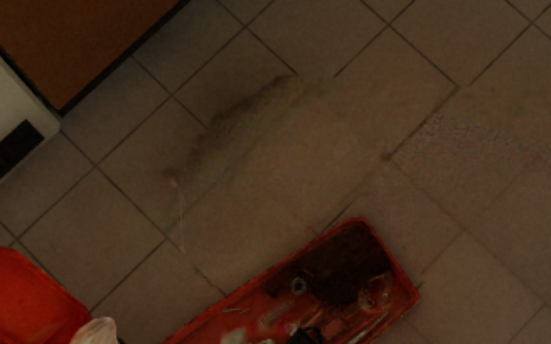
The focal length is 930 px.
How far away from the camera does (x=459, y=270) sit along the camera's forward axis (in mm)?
1717

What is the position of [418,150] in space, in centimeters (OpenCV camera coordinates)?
(27.7, -4.1, 178.7)

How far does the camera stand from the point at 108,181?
5.947 feet

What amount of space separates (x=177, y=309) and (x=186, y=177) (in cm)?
25.4

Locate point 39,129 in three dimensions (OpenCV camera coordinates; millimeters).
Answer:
(-437, -79, 1763)

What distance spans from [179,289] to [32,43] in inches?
20.57

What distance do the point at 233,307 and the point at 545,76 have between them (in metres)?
0.76

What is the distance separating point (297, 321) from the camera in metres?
1.71

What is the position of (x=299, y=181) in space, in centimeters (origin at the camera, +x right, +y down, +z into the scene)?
(4.6, 1.8, 178.7)

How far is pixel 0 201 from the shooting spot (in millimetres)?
1816

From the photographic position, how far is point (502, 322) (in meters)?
1.68

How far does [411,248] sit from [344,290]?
161mm

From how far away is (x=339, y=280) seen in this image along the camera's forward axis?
5.484 ft

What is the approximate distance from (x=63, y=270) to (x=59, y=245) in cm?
5.0

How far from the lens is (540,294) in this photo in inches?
66.69

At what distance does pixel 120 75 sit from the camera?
73.72 inches

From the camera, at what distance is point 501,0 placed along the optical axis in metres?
1.86
